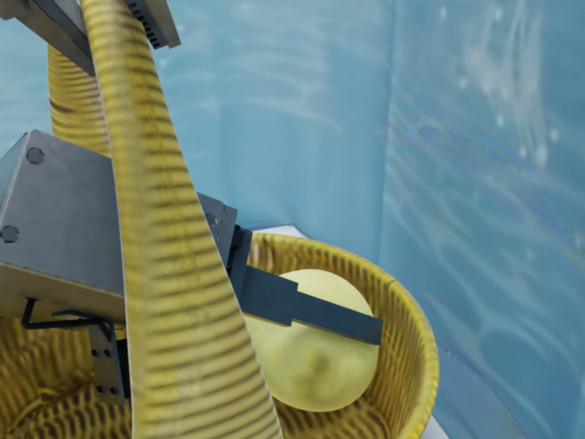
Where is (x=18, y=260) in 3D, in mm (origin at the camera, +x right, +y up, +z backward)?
(-81, -12, -190)

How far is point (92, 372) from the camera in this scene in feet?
1.345

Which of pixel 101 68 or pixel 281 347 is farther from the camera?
pixel 281 347

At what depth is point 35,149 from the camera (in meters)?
0.198

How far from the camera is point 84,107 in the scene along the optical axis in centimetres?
35.7

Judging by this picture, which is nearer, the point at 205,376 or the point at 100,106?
the point at 205,376

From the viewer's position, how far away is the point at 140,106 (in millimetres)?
147

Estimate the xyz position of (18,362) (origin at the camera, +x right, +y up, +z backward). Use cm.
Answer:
(-16.1, -8.4, -37.7)

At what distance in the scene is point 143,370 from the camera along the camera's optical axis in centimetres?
15.0

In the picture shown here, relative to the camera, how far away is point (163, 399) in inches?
6.00

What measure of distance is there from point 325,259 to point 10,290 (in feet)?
0.660

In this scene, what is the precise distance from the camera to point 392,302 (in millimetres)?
355

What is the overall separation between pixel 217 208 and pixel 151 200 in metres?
0.088

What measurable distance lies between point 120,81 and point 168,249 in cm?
4.0

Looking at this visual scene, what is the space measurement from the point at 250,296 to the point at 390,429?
0.449 feet

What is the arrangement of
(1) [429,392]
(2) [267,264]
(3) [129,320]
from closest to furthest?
(3) [129,320]
(1) [429,392]
(2) [267,264]

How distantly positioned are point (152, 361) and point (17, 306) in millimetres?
161

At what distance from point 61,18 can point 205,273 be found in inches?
2.55

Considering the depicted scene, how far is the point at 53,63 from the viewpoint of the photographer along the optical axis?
13.26 inches

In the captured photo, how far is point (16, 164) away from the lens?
19.7 cm

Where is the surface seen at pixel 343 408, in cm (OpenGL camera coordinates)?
(3.0, -11.1, -37.7)

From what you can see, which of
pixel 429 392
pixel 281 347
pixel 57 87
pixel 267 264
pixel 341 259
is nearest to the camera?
pixel 429 392

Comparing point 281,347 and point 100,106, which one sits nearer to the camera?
point 281,347
